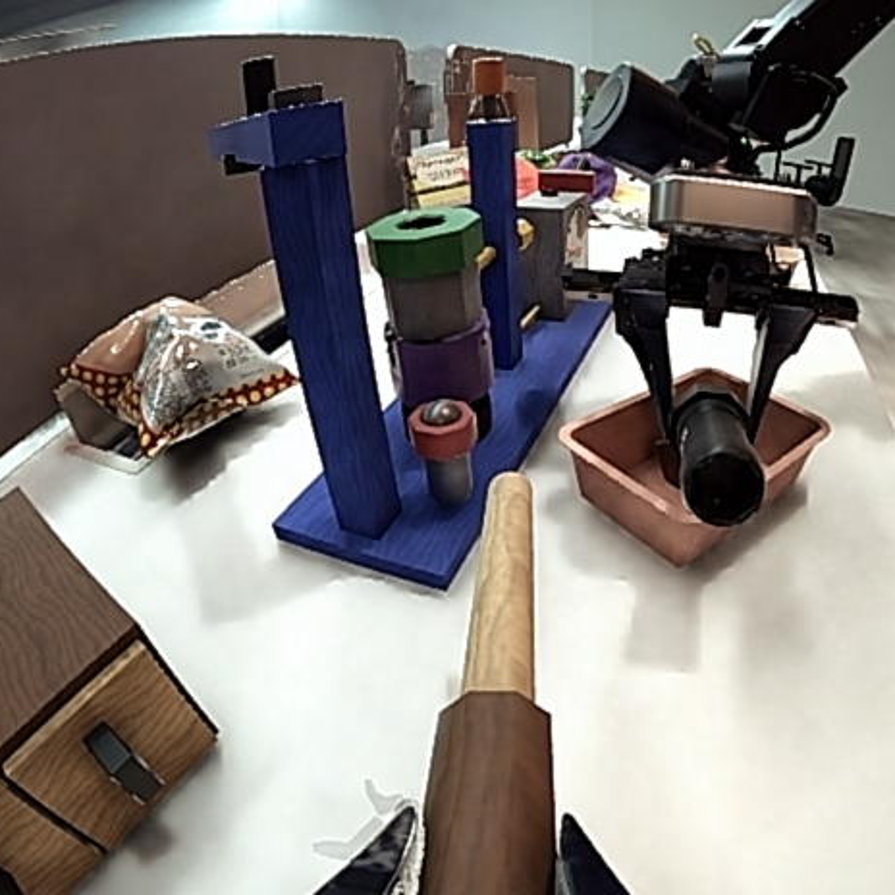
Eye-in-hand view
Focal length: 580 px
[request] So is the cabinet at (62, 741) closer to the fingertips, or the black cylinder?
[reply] closer: the cabinet
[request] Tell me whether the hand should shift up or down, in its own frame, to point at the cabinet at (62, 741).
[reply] down
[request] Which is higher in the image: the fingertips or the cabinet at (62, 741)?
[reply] the cabinet at (62, 741)
